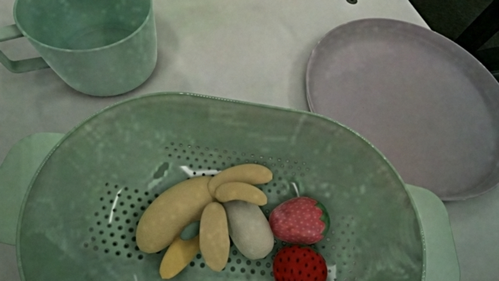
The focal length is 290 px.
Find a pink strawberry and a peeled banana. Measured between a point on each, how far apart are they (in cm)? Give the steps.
Pink strawberry: at (291, 217), depth ≈ 25.3 cm
Peeled banana: at (203, 200), depth ≈ 25.3 cm
Difference in the image plane ≈ 7.7 cm
Depth difference = 25.3 - 25.3 = 0.0 cm
Straight-line distance = sqrt(difference in the image plane^2 + depth difference^2) = sqrt(7.7^2 + 0.0^2) = 7.7 cm
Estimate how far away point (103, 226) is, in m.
0.254
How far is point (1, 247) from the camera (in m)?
0.255
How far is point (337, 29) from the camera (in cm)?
40.6
